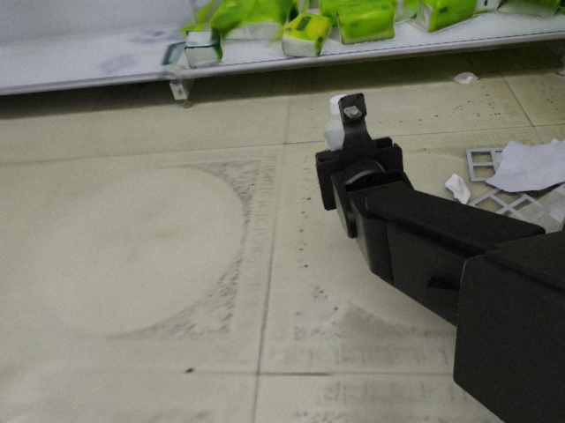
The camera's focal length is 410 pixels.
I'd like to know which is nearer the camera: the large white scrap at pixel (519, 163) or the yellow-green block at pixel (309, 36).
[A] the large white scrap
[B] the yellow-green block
[A] the large white scrap
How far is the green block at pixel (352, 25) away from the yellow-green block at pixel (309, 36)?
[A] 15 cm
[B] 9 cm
[B] 9 cm
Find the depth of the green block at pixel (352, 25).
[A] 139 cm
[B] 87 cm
[B] 87 cm
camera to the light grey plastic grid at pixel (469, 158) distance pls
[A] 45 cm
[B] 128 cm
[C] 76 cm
[C] 76 cm
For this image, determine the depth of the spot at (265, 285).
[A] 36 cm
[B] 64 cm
[B] 64 cm
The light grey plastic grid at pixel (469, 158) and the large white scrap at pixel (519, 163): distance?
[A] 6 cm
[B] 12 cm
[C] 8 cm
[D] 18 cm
[C] 8 cm
